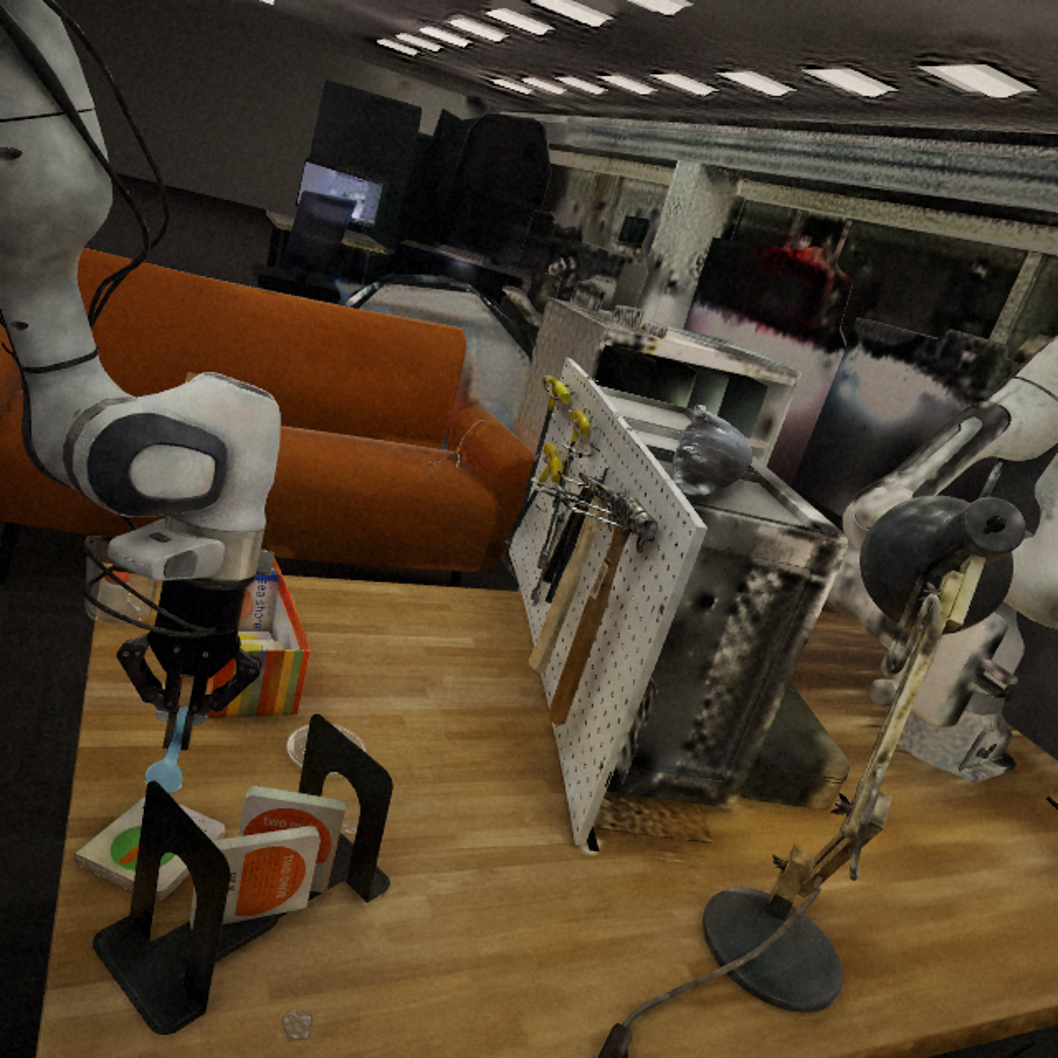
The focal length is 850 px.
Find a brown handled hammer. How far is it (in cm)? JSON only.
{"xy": [582, 650], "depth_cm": 102.2}
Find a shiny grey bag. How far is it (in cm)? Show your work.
Position in the image: (706, 445)
Edges: (678, 442), (745, 472)
Size in the image = √((745 - 678)² + (472 - 442)²) = 73 px
True size ≈ 10.2 cm
Distance from the camera = focal length × true size / size in the image = 850 × 10.2 / 73 = 118.8 cm
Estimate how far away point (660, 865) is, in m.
0.980
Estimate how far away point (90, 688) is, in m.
0.999
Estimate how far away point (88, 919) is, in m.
0.725
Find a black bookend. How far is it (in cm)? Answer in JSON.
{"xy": [166, 1002], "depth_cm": 67.4}
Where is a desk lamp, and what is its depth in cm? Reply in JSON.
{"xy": [939, 569], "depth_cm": 83.9}
